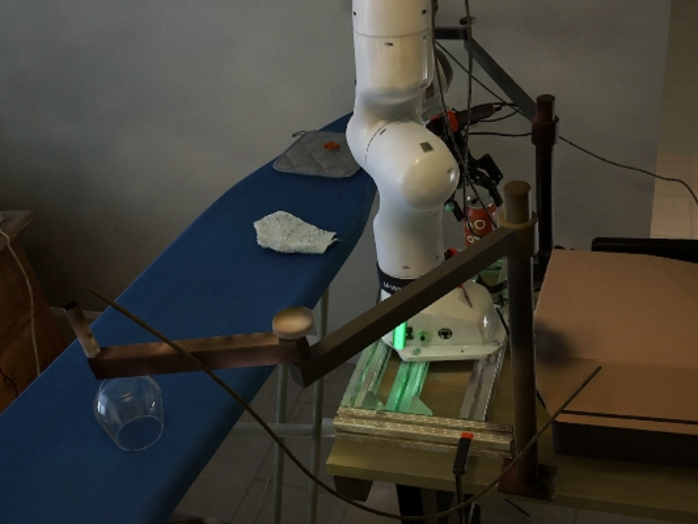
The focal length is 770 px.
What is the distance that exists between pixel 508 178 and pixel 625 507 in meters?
1.120

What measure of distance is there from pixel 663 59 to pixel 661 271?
2.520 feet

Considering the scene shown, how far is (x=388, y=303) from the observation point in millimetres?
752

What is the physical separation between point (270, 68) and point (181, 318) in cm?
92.9

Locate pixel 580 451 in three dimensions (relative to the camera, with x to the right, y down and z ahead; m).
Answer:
(0.329, 0.269, 1.086)

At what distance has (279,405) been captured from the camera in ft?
6.044

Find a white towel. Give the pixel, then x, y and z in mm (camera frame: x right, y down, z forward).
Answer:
[274,227], at (-144, -67, 1498)

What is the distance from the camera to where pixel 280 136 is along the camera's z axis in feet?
7.144

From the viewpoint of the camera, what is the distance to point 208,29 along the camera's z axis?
6.759ft

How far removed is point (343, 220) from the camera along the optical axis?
158.8 centimetres

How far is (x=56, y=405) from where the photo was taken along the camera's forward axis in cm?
122.7

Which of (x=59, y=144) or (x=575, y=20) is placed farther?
(x=59, y=144)

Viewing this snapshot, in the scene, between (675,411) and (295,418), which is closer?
(675,411)

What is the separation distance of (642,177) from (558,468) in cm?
102.8

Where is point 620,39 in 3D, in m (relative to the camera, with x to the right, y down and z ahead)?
(0.612, -0.501, 1.722)

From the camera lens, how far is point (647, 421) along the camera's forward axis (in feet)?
3.212

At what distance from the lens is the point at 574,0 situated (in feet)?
5.604

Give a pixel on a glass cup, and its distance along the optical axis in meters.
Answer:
(131, 401), 1.080 meters

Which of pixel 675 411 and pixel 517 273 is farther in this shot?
pixel 675 411
